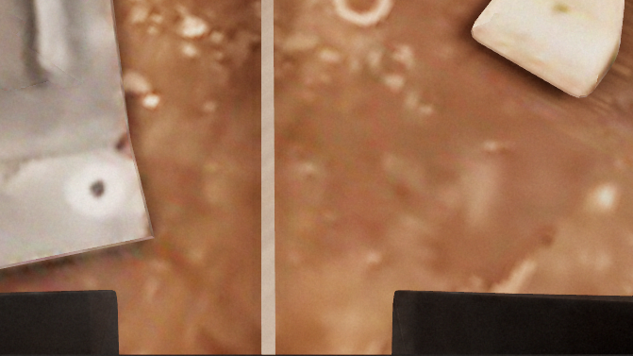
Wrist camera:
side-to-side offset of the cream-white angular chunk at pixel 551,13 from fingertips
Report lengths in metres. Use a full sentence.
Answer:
The lateral offset of the cream-white angular chunk at pixel 551,13 from the gripper fingertips is 0.07 m right.
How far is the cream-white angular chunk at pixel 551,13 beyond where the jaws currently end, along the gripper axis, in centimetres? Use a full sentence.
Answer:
The fingertips would draw level with the cream-white angular chunk at pixel 551,13 after a forward move of 9 cm.
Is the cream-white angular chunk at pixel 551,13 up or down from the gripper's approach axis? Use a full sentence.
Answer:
In the gripper frame, pointing straight at the cream-white angular chunk at pixel 551,13 requires the gripper to move up.
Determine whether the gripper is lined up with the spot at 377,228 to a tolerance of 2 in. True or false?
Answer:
True
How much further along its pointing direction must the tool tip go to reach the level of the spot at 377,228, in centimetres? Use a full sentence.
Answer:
Moving straight along its axis, the tool tip reaches the level of the spot at 377,228 after 8 cm.
